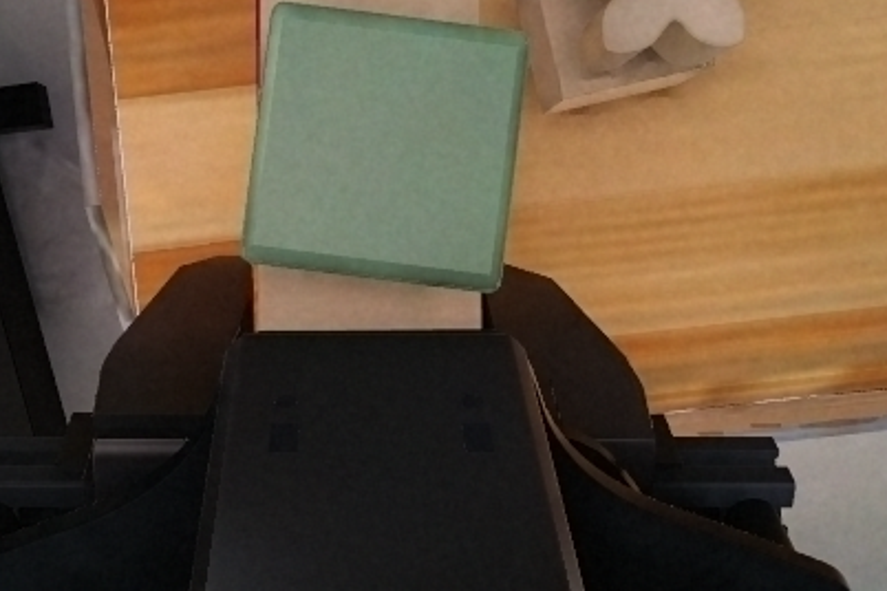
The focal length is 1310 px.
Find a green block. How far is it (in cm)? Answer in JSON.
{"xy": [345, 102], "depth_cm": 14.3}
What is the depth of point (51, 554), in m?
0.14
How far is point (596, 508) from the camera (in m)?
0.13
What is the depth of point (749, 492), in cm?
15.3
